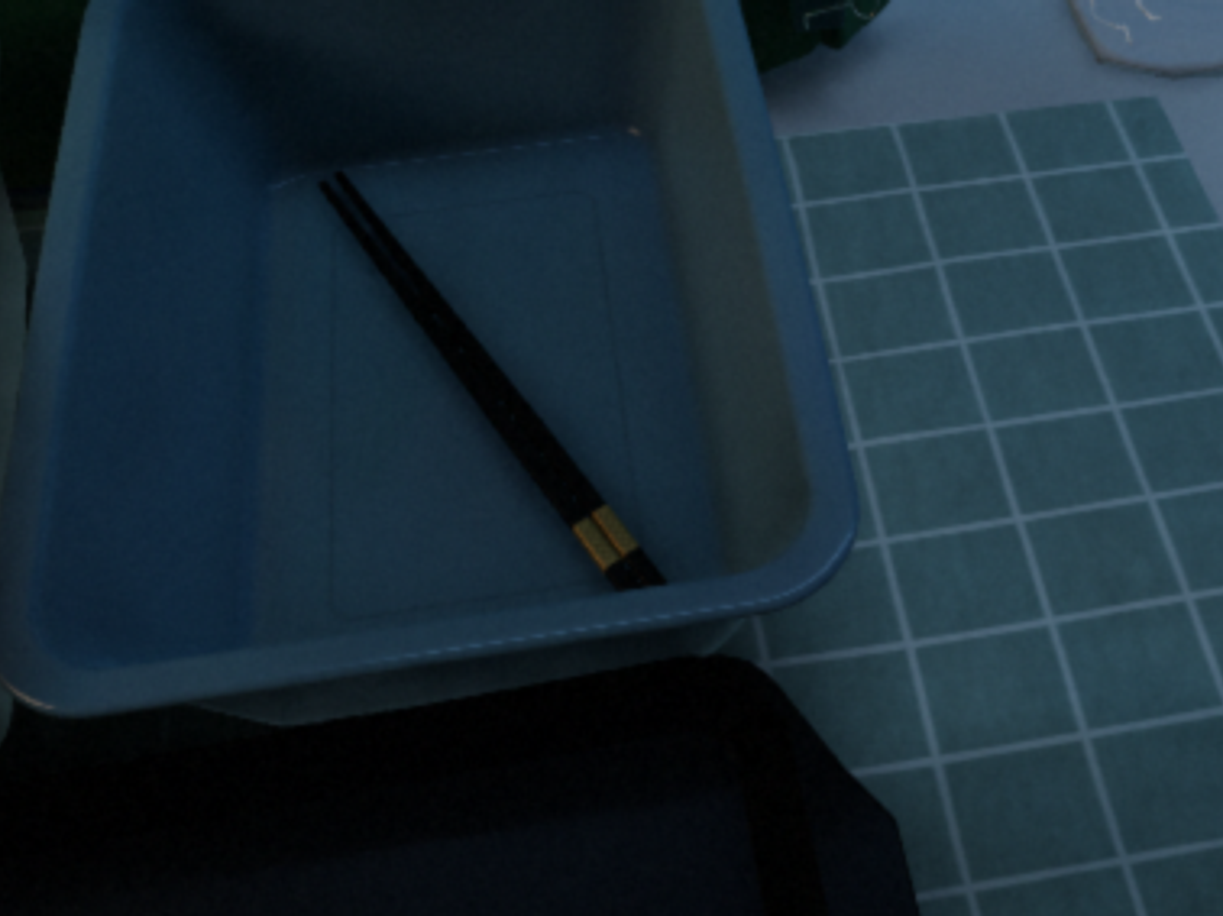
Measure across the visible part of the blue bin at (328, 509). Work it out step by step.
Real span ≈ 23.3 cm
Edge pixels: (22, 362), (828, 362)
Apparent span = 828 - 22 = 806 px
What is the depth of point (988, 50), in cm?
57.5
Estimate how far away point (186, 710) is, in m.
0.408
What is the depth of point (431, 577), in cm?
42.8
